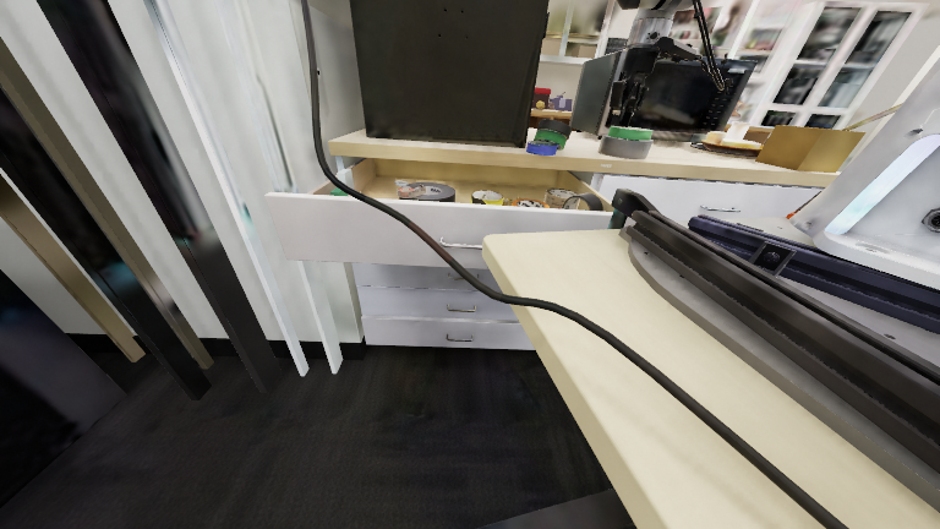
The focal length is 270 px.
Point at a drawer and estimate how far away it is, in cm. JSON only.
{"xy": [496, 328], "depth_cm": 107.4}
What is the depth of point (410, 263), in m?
0.581
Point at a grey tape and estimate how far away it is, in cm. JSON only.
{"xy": [610, 142], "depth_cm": 79.8}
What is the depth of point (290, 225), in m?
0.531
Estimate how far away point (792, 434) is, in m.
0.124
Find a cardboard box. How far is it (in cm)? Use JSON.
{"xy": [818, 156], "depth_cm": 77.9}
